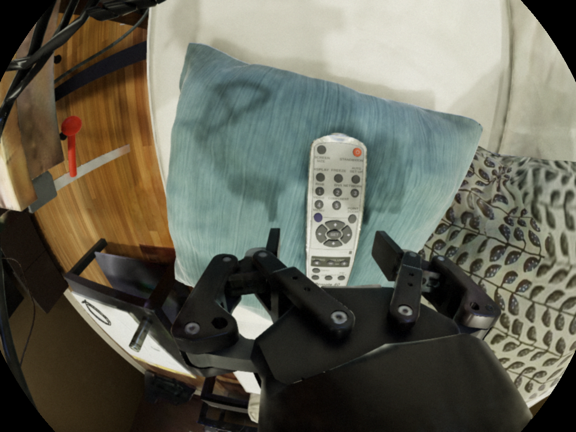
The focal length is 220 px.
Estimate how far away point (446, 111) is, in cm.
25.5
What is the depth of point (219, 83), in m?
0.18
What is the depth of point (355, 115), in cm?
16.6
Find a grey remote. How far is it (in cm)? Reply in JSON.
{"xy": [329, 205], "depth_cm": 17.0}
